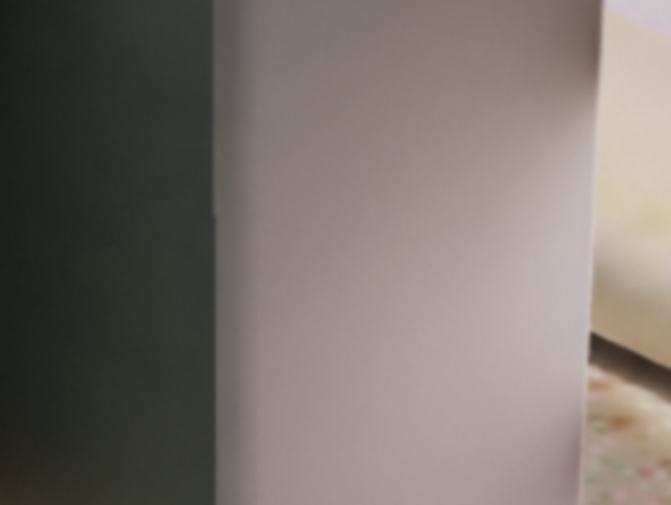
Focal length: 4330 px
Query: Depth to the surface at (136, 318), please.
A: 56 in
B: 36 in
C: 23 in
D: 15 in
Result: D
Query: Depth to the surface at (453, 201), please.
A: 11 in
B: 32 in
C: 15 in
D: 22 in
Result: C
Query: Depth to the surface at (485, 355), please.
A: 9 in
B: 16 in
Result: B
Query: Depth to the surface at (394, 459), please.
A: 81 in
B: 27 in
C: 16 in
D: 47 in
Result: C
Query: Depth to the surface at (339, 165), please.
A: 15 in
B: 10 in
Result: A
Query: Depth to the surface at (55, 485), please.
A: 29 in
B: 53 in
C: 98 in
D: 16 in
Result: D
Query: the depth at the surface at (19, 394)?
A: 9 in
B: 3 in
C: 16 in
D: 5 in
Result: C
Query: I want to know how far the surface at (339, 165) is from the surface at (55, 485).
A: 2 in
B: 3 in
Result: A
